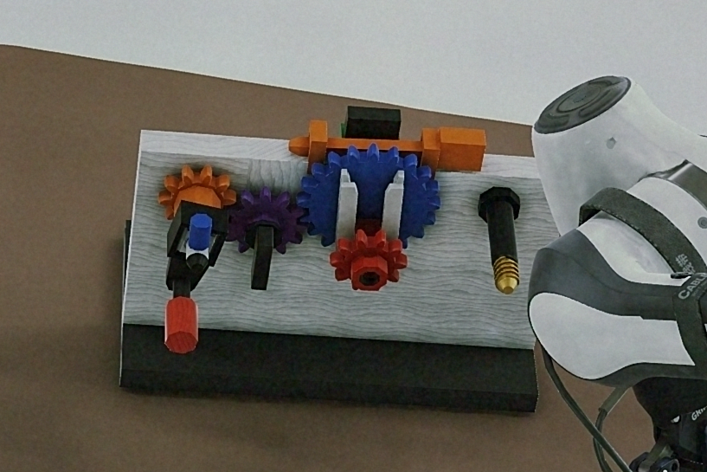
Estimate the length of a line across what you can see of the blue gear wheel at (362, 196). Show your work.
Actual size: about 10.3 cm
Edge pixels: (296, 198), (435, 194)
Apparent size = sqrt((435 - 296)^2 + (198 - 194)^2) = 139 px
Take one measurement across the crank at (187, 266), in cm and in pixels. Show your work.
Actual size: about 10.8 cm
Edge pixels: (166, 345), (205, 205)
Apparent size = sqrt((205 - 166)^2 + (345 - 205)^2) = 145 px
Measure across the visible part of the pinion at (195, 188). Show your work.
Actual size: about 5.5 cm
Edge pixels: (158, 196), (229, 182)
Apparent size = sqrt((229 - 158)^2 + (196 - 182)^2) = 72 px
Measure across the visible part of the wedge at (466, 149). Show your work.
Actual size: about 3.4 cm
Edge pixels: (439, 147), (484, 151)
Apparent size = sqrt((484 - 439)^2 + (151 - 147)^2) = 45 px
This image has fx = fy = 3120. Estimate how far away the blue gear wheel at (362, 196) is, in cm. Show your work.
Depth = focal length * actual size / apparent size = 3120 * 10.3 / 139 = 231.2 cm
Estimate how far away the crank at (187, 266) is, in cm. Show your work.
Depth = focal length * actual size / apparent size = 3120 * 10.8 / 145 = 232.4 cm
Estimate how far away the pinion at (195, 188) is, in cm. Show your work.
Depth = focal length * actual size / apparent size = 3120 * 5.5 / 72 = 238.3 cm
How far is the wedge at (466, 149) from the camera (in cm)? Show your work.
Depth = focal length * actual size / apparent size = 3120 * 3.4 / 45 = 235.7 cm
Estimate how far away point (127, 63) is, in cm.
268.0
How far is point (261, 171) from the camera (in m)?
2.313
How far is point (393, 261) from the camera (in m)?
2.305
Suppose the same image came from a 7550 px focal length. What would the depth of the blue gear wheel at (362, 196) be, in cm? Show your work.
Depth = focal length * actual size / apparent size = 7550 * 10.3 / 139 = 559.5 cm
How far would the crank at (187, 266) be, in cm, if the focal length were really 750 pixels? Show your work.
Depth = focal length * actual size / apparent size = 750 * 10.8 / 145 = 55.9 cm
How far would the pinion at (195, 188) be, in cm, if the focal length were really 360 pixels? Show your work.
Depth = focal length * actual size / apparent size = 360 * 5.5 / 72 = 27.5 cm
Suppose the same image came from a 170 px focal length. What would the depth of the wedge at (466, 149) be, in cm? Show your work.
Depth = focal length * actual size / apparent size = 170 * 3.4 / 45 = 12.8 cm
